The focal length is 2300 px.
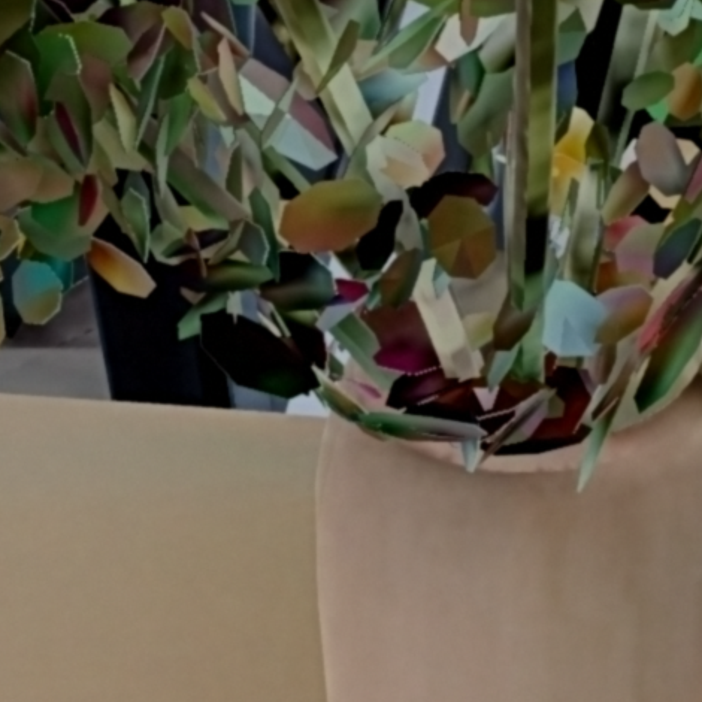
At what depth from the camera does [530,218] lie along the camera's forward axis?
0.743 feet

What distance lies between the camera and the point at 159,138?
0.240 metres

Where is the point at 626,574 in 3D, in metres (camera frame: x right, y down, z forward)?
(0.032, 0.026, 0.264)

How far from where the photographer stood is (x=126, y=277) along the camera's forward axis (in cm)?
25.5

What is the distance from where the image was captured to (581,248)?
267mm

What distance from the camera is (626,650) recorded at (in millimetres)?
268

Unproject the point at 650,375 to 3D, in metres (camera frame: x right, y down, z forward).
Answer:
(0.034, 0.003, 0.260)

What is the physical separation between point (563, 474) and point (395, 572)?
0.97 inches

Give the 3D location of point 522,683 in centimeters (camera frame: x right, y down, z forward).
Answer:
(2.0, 3.9, 27.0)

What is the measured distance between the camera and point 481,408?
10.00 inches

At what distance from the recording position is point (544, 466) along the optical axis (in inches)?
10.24

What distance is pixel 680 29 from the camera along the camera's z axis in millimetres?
255

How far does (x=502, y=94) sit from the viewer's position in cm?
24.6

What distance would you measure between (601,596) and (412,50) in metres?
0.069
